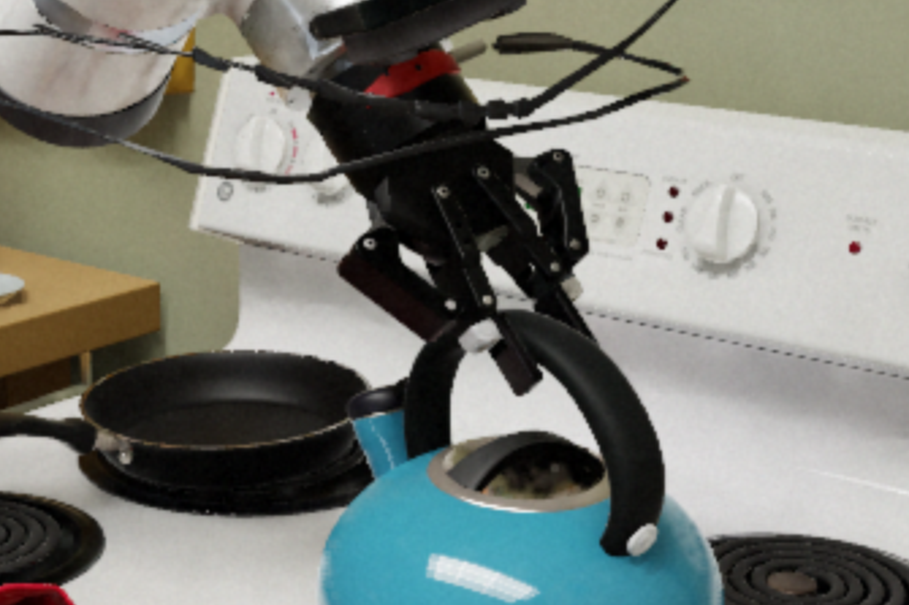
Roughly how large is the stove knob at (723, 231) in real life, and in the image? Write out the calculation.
True size ≈ 5.1 cm
Endpoints: (723, 184), (723, 263)
Size in pixels = 263 - 184 = 79 px
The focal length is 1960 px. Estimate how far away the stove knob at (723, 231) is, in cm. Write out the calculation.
Depth = focal length × true size / size in pixels = 1960 × 5.1 / 79 = 126.5 cm
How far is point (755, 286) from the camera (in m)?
1.280
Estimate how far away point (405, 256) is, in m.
1.454
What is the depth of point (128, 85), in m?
0.973
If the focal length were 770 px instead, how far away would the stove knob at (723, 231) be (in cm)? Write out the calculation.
Depth = focal length × true size / size in pixels = 770 × 5.1 / 79 = 49.7 cm
